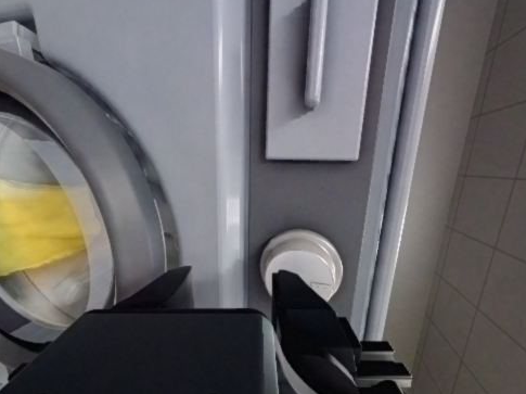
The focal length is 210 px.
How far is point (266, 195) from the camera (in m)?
0.131
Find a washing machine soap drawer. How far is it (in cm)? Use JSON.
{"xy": [331, 111], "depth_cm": 10.8}
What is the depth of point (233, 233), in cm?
13.6
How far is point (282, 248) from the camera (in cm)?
12.0
